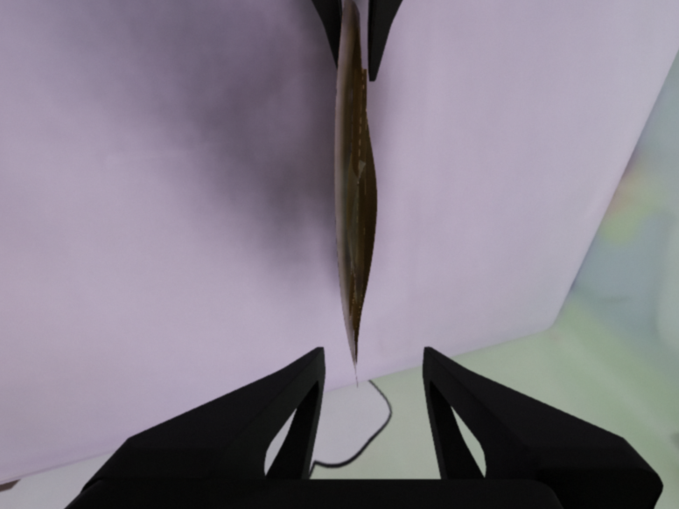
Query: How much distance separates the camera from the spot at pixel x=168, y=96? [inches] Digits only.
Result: 7.4
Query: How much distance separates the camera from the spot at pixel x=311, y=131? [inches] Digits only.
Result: 8.8
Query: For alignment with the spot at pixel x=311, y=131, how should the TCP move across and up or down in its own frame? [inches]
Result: 1.9 left and 4.2 up
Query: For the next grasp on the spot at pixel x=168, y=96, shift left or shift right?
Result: left
